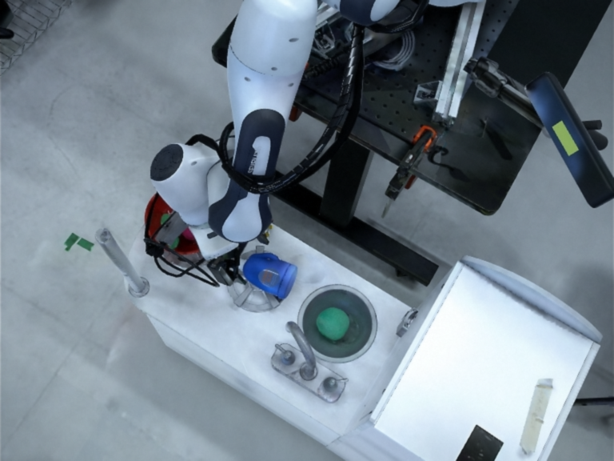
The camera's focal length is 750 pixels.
1. Can the hand, opened 10 cm, get around the blue bottle located at (279, 282)? Format: JSON
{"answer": true}
2. How long would the blue bottle located at (279, 282) be if I held it up to a ruler in centimetres? Format: JSON
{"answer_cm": 11}
3. Quick one: depth of the toy tap spout in centimetres? Format: JSON
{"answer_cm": 138}
4. Distance, the blue bottle located at (279, 282) to the toy tap spout located at (291, 328) in centimetres? Format: JSON
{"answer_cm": 14}
